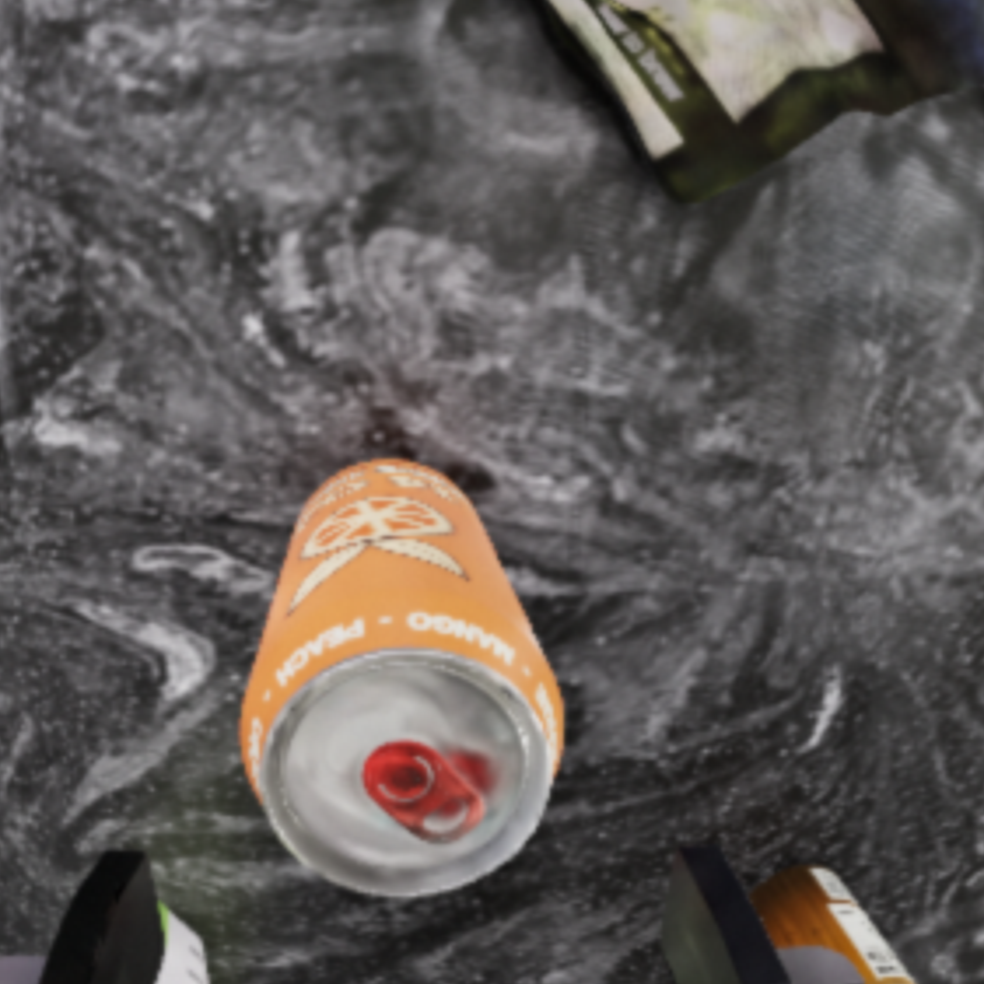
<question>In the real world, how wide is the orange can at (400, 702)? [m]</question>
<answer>I'd put it at 0.06 m.</answer>
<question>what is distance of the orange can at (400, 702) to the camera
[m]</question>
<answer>It's about 0.15 m away.</answer>
